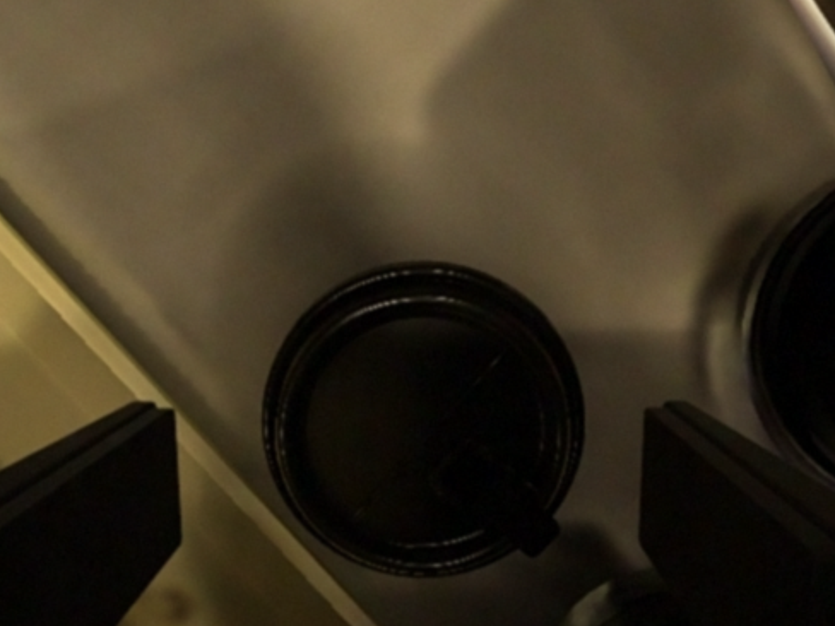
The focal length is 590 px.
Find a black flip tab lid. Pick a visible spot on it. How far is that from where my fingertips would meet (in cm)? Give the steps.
Where the fingertips would meet: at (410, 477), depth ~ 9.1 cm
Black flip tab lid: at (384, 454), depth ~ 15.7 cm
Ahead = object depth - fingertip depth = 15.7 - 9.1 = 6.6 cm
Right of the fingertips ~ -1.0 cm
Down from the fingertips ~ 1.4 cm
Distance = sqrt(ahead**2 + right**2 + down**2) = sqrt(6.6**2 + (-1.0)**2 + 1.4**2) = 6.8 cm
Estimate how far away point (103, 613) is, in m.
0.07
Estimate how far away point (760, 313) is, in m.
0.15
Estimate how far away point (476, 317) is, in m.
0.15
